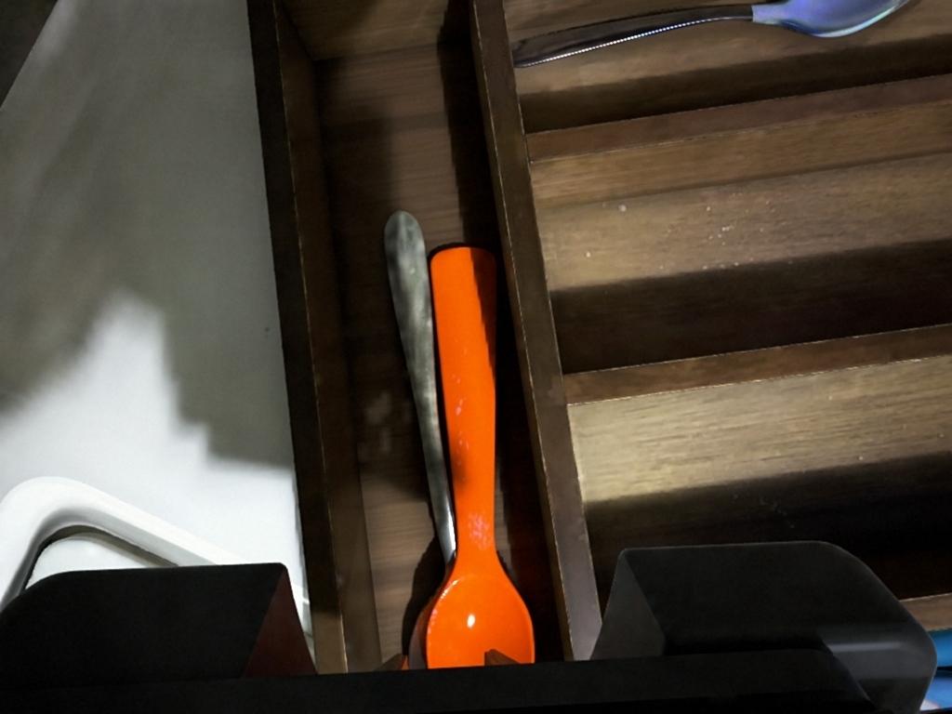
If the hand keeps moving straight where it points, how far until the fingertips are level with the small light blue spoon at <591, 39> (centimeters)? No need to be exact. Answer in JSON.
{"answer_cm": 14}
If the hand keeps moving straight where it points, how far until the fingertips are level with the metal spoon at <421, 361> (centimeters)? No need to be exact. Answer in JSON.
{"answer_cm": 8}
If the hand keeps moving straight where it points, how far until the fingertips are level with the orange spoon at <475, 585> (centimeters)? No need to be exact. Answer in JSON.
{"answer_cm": 4}
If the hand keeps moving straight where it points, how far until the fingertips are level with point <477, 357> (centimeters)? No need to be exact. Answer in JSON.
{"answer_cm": 8}
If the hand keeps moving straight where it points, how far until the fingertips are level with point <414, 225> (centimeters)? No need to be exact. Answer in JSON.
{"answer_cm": 11}
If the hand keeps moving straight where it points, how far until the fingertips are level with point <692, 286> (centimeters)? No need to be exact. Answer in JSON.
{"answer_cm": 10}
